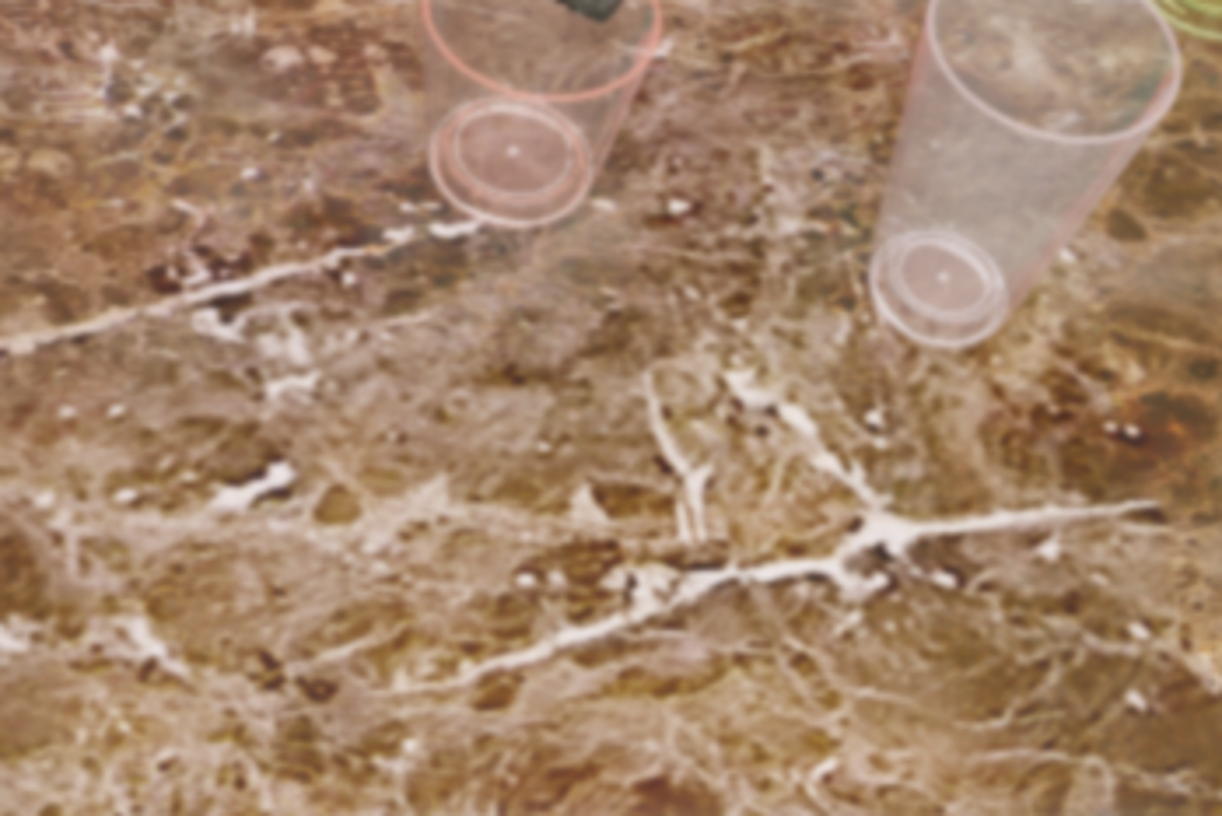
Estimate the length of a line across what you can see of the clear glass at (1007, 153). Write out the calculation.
True span ≈ 7.4 cm
Opposite edges: (910, 80), (1088, 214)
Apparent span = √((1088 − 910)² + (214 − 80)²) = 223 px
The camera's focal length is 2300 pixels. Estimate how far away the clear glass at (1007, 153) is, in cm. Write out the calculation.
Depth = focal length × true span / apparent span = 2300 × 7.4 / 223 = 76.3 cm
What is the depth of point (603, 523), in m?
0.78
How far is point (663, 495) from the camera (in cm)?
79.1
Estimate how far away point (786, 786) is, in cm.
73.2
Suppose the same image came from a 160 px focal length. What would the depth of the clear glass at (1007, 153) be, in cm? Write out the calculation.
Depth = focal length × true span / apparent span = 160 × 7.4 / 223 = 5.3 cm
